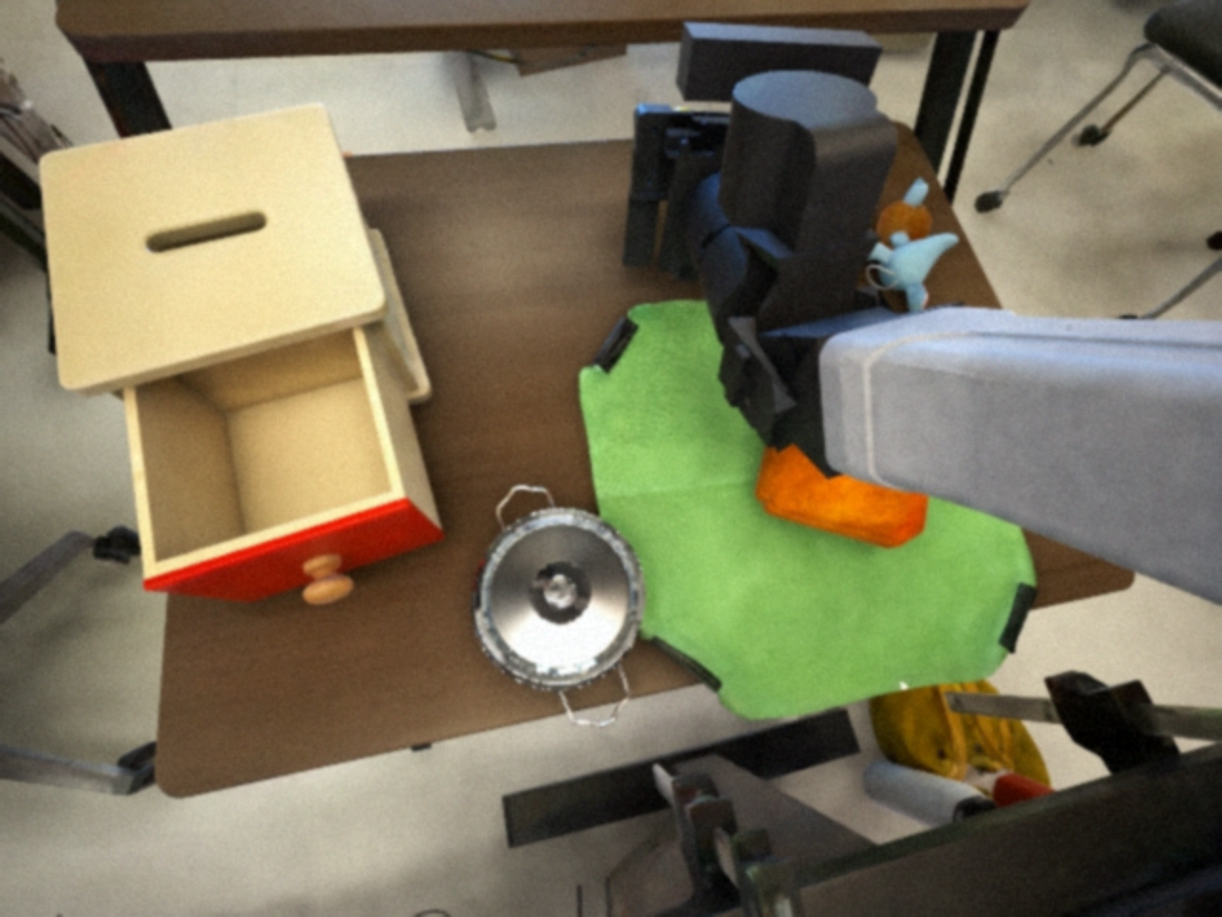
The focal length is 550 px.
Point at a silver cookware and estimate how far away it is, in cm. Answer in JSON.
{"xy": [527, 600], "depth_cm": 31.2}
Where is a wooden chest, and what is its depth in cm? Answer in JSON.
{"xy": [268, 486], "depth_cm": 34.0}
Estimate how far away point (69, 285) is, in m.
0.27
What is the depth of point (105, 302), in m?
0.27
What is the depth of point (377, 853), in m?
0.86
